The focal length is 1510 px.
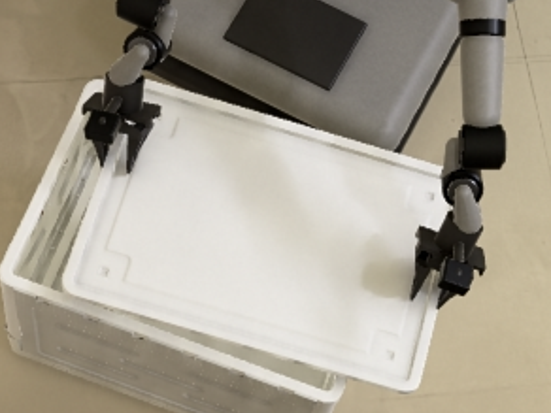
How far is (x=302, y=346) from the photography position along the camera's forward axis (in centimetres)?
214.8

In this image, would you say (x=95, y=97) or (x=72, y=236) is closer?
(x=95, y=97)

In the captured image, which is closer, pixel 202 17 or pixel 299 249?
pixel 299 249

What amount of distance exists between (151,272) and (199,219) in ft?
0.358

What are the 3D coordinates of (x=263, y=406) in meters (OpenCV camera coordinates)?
(-0.019, 0.301, 2.264)

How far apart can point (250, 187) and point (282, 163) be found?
6.5 centimetres

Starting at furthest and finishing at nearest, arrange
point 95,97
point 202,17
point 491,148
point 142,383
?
point 202,17 → point 142,383 → point 95,97 → point 491,148

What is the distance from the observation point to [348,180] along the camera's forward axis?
2268mm

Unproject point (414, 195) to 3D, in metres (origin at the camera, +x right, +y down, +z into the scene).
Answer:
(0.209, -0.017, 2.272)

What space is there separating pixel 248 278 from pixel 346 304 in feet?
0.482

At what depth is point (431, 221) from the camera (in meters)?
2.257

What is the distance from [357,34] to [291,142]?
1.103 feet

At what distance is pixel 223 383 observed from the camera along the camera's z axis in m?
2.246

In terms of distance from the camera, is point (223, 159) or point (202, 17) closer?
point (223, 159)

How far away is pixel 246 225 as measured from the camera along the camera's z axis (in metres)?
2.216

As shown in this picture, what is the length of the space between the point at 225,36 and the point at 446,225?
592 millimetres

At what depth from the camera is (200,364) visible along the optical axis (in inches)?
85.95

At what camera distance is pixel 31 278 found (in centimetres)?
241.0

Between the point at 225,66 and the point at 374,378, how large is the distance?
25.66 inches

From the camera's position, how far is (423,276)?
213.9cm

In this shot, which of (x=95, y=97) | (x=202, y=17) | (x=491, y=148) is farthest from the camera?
(x=202, y=17)

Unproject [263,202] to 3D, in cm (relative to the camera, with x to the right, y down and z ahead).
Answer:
(-1.8, -0.6, 223.5)

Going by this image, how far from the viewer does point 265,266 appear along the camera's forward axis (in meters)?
2.191
